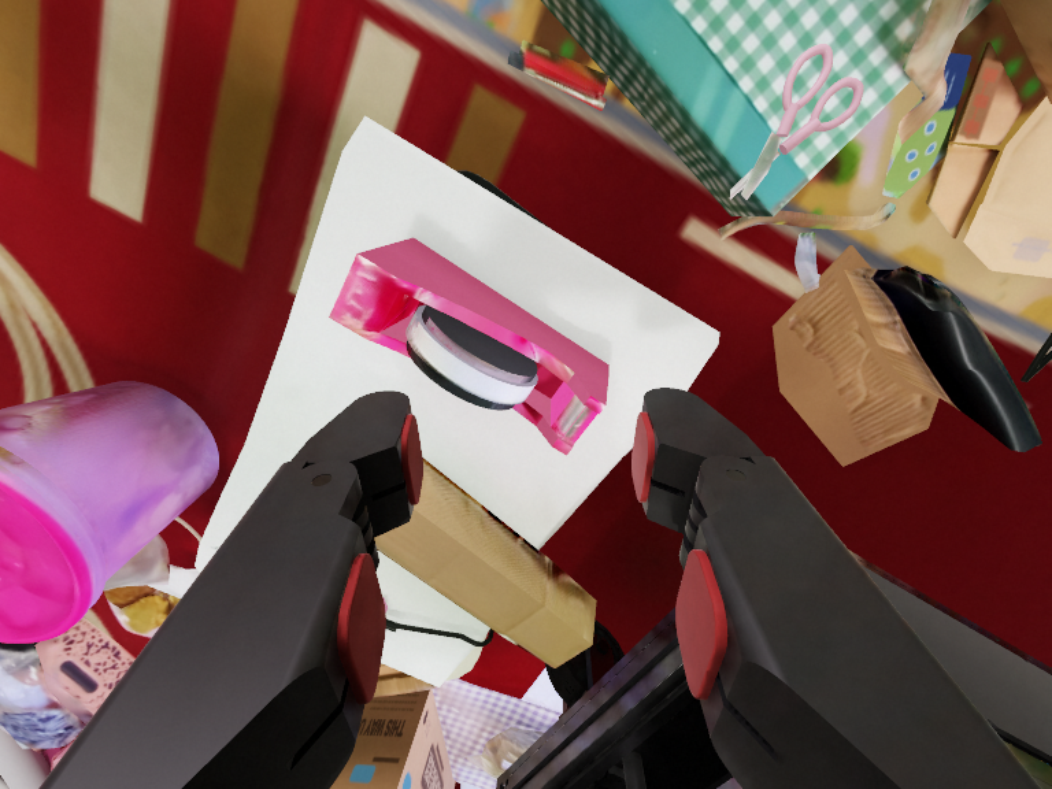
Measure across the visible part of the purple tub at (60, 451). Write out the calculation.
Physical span ~ 20.6 cm
Edges: (50, 505), (196, 413)
Span in pixels = sqrt((196 - 50)**2 + (505 - 413)**2) = 173 px
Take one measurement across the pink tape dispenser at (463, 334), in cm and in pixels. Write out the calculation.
Physical span ~ 16.8 cm
Edges: (352, 265), (595, 417)
Span in pixels = sqrt((595 - 352)**2 + (417 - 265)**2) = 287 px
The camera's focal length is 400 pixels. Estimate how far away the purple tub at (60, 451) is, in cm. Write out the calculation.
Depth = focal length * physical span / span in pixels = 400 * 20.6 / 173 = 47.6 cm
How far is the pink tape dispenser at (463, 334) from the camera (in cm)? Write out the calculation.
Depth = focal length * physical span / span in pixels = 400 * 16.8 / 287 = 23.4 cm
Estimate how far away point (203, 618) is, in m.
0.088
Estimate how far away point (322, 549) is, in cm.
10.4
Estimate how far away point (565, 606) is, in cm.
38.2
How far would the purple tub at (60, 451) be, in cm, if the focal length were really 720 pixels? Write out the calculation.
Depth = focal length * physical span / span in pixels = 720 * 20.6 / 173 = 85.7 cm
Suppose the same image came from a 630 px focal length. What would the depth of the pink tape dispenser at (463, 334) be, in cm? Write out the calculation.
Depth = focal length * physical span / span in pixels = 630 * 16.8 / 287 = 36.9 cm
